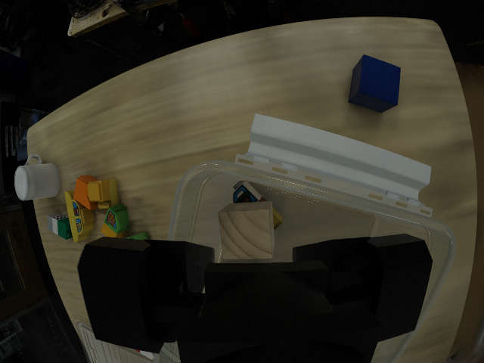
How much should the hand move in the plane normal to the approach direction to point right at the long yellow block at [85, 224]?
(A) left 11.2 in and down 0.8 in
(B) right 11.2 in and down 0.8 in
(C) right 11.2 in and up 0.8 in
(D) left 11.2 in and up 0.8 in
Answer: (A) left 11.2 in and down 0.8 in
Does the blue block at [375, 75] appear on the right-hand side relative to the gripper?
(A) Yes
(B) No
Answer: (A) Yes
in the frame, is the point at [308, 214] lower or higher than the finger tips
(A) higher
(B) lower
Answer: (A) higher
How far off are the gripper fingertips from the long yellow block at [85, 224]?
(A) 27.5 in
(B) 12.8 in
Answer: (B) 12.8 in
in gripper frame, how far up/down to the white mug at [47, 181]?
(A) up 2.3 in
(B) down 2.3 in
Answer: (A) up 2.3 in
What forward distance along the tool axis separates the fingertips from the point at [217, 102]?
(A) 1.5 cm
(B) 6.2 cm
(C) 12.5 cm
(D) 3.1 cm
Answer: (C) 12.5 cm
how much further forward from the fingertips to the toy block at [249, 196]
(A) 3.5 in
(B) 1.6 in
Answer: (A) 3.5 in
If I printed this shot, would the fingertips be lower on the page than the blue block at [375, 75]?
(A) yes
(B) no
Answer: (A) yes
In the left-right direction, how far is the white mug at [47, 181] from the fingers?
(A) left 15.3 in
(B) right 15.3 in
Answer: (A) left 15.3 in
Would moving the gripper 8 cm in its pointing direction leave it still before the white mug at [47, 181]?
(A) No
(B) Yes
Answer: (B) Yes
